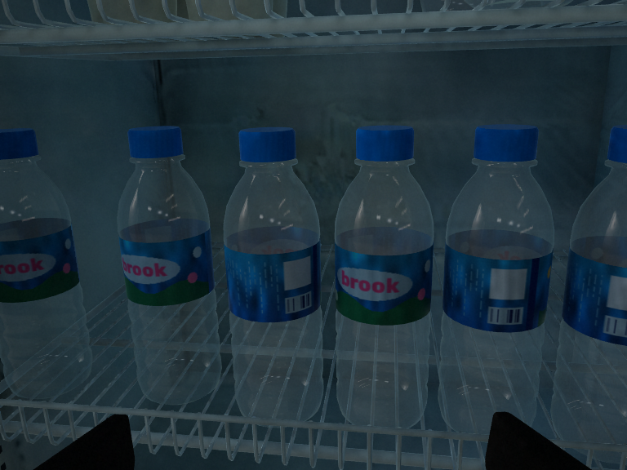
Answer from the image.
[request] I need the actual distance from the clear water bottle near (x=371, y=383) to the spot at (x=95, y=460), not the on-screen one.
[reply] 22.0cm
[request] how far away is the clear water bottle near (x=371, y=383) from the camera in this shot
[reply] 29.8cm
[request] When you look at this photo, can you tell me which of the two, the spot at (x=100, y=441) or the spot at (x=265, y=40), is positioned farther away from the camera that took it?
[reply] the spot at (x=265, y=40)
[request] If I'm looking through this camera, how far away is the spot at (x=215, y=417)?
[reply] 28.0cm
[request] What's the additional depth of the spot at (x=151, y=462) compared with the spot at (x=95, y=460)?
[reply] 50.0cm
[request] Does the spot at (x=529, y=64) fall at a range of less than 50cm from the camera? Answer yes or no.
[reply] no
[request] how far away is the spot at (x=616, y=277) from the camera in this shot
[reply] 25.2cm
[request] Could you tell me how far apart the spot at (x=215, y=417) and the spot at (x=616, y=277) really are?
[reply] 20.9cm
